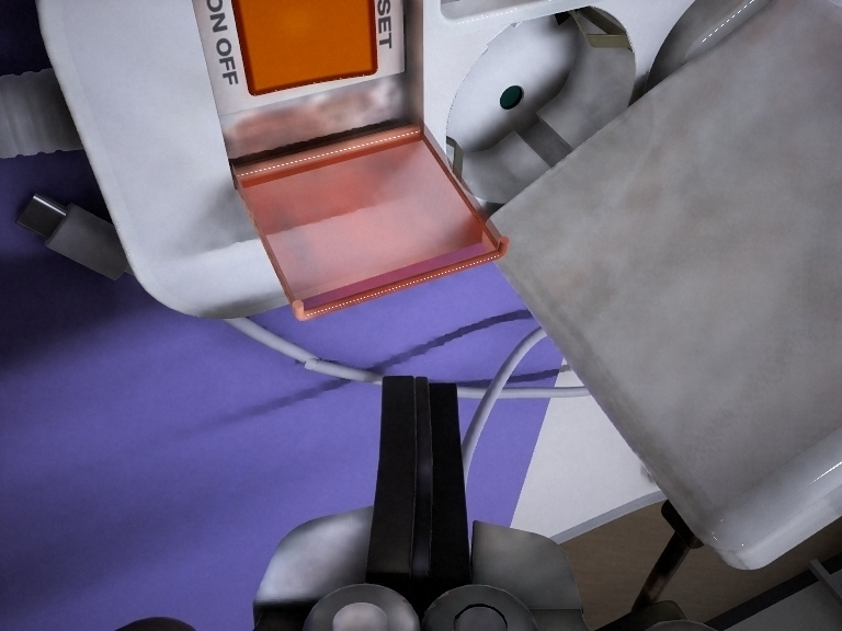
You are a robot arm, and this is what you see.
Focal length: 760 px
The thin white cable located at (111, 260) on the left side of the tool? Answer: yes
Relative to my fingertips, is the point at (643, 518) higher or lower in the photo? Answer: lower
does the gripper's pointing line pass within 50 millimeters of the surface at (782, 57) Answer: no
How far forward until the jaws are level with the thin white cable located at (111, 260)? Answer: 48 millimeters
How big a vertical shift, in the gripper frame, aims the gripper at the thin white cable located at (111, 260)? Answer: up by 6 millimeters
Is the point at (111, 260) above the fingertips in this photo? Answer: yes
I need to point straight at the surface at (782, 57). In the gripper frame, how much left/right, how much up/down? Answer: right by 60 millimeters, then up by 48 millimeters
